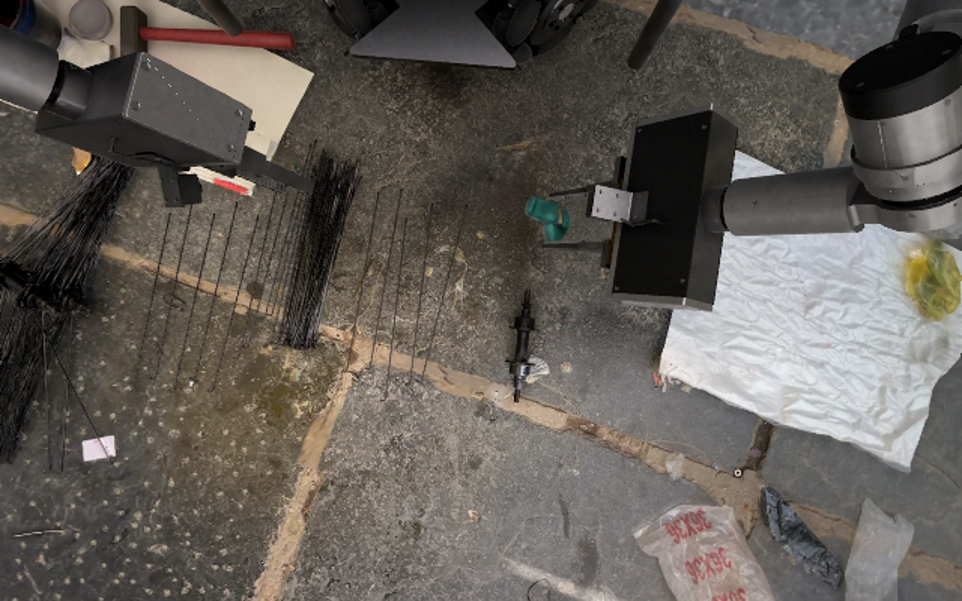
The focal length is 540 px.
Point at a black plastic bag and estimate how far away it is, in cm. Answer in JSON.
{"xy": [783, 523], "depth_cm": 73.5}
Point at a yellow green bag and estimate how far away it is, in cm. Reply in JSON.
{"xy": [944, 286], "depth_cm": 72.5}
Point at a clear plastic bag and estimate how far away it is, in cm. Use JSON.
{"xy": [699, 565], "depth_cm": 71.3}
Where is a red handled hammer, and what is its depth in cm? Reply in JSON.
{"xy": [130, 20], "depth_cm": 74.2}
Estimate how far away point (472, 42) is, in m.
0.616
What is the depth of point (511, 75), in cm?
76.8
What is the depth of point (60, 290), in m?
0.727
